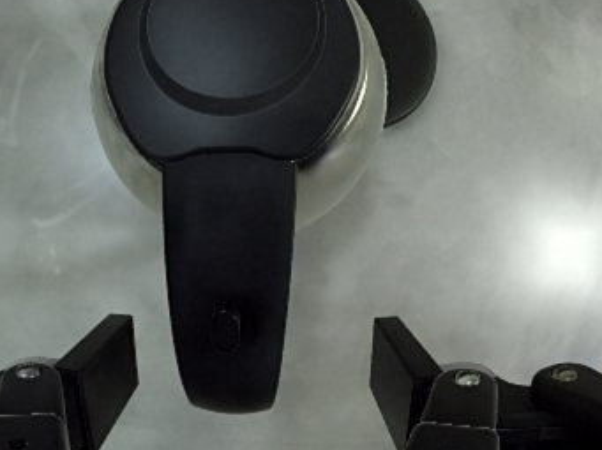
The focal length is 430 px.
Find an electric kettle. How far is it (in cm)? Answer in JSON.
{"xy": [219, 46], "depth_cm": 12.4}
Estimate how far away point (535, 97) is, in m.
0.380
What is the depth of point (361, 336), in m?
0.332
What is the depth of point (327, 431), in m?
0.319
